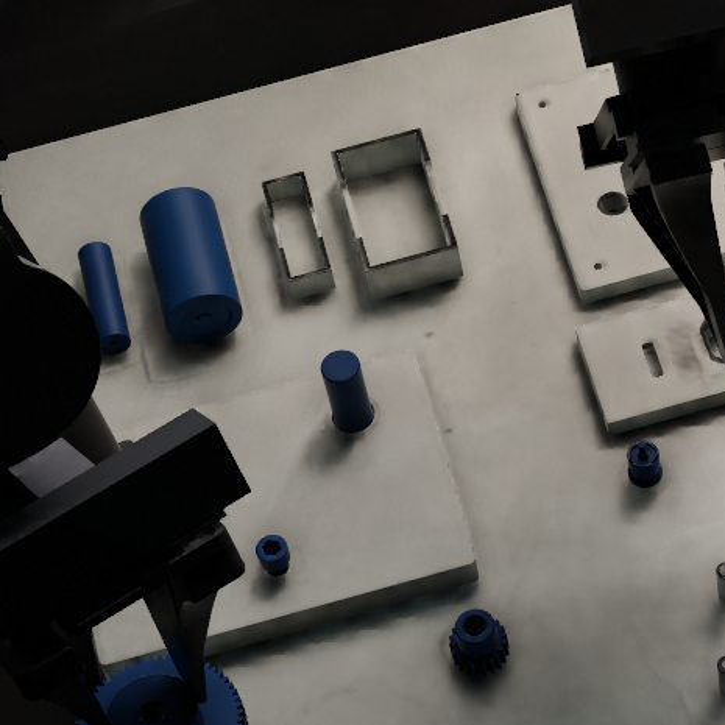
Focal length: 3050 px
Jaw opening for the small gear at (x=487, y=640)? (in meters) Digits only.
0.02

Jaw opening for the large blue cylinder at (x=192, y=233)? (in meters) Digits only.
0.03

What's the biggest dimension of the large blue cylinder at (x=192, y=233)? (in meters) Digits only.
0.07

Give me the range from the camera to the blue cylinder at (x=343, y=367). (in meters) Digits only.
1.19

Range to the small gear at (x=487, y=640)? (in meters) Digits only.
1.15

